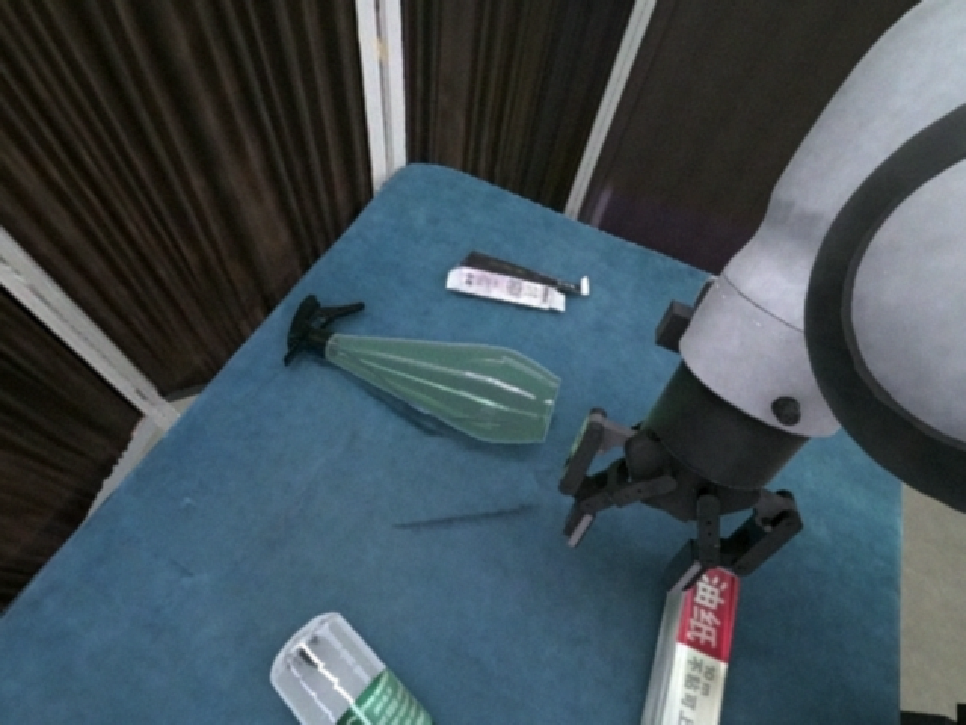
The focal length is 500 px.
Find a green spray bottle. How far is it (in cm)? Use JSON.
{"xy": [446, 384], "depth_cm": 44.7}
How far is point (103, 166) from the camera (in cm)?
57.4
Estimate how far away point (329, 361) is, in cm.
52.6
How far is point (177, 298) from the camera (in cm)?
76.6
